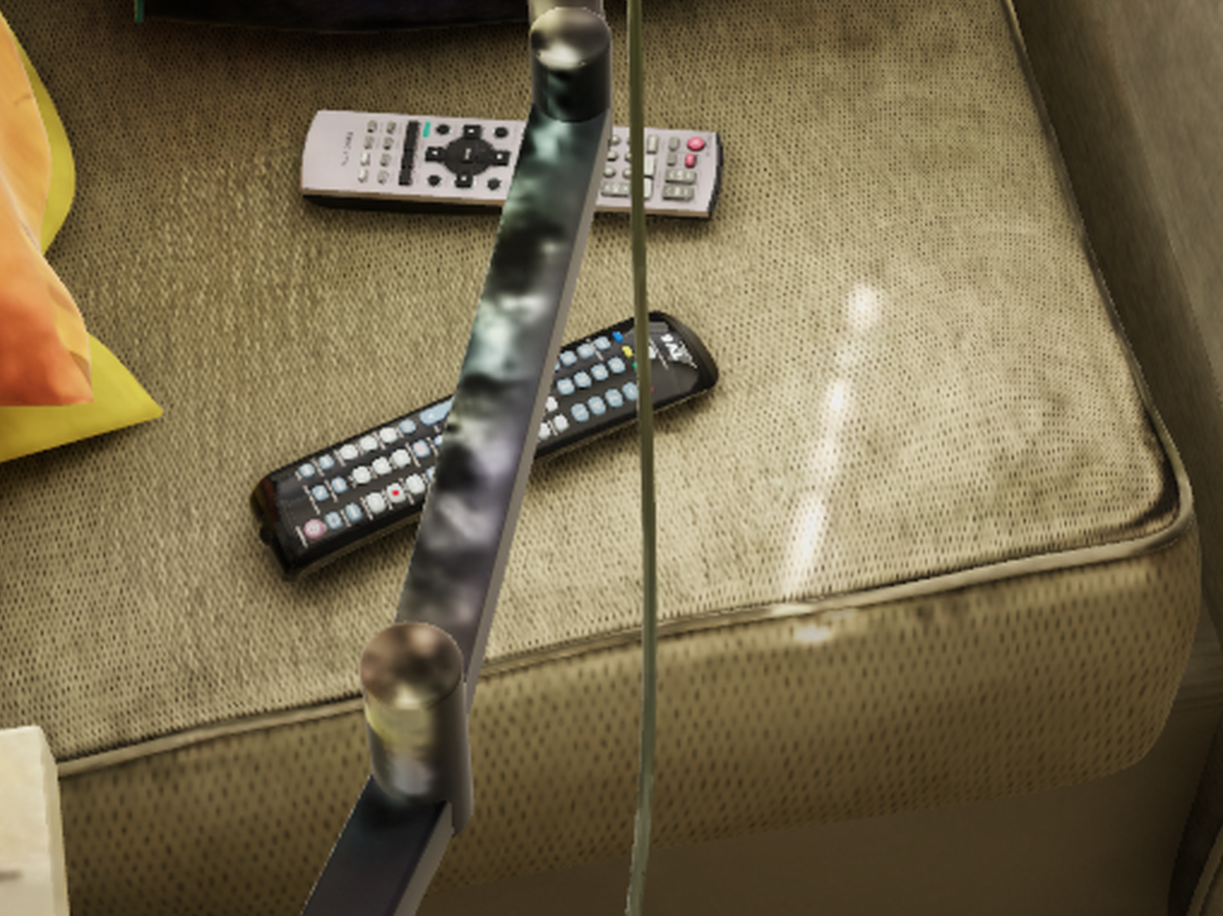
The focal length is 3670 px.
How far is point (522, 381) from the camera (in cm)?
106.9
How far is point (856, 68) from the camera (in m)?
1.78
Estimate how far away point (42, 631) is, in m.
1.58
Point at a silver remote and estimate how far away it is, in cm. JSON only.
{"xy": [467, 155], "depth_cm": 171.4}
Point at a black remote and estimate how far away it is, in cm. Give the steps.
Position in the image: (376, 484)
Edge pixels: (342, 440), (389, 533)
Size in pixels = √((389 - 342)² + (533 - 440)²) = 104 px
Physical size ≈ 4.7 cm
Distance = focal length · physical size / size in pixels = 3670 · 4.7 / 104 = 165.9 cm
